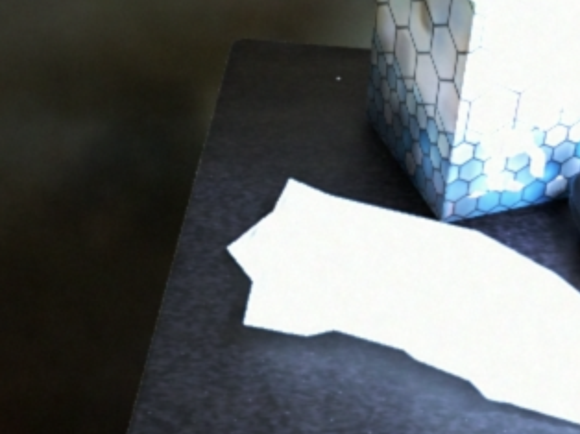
Between the surface at <294, 72> and the patterned tissue box @ <481, 6>, the distance is 21.3 cm.
The segment joining the surface at <483, 279> and the surface at <420, 316> has a length of 4.8 cm.
From the lens, the surface at <483, 279> is about 52.2 cm away.
The patterned tissue box @ <481, 6> has a depth from the camera of 48.6 cm.
Along the camera's viewing axis, the surface at <248, 47> is 70.5 cm out.
The camera is separated from the surface at <211, 231> by 55.8 cm.
The surface at <141, 165> sits 91.0 cm from the camera.
Between the surface at <477, 69> and the surface at <248, 47>, the distance is 23.0 cm.
